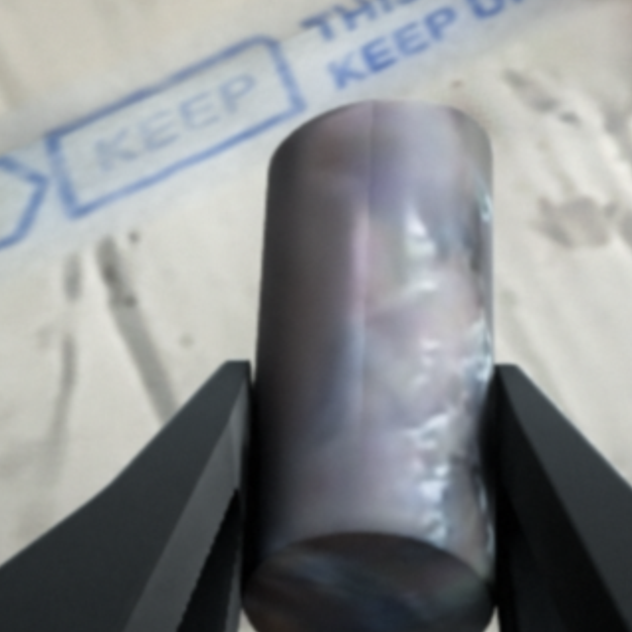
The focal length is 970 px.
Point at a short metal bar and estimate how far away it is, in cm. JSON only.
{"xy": [365, 440], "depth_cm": 9.9}
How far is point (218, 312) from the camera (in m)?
0.196
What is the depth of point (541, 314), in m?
0.194
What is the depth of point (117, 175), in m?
0.207
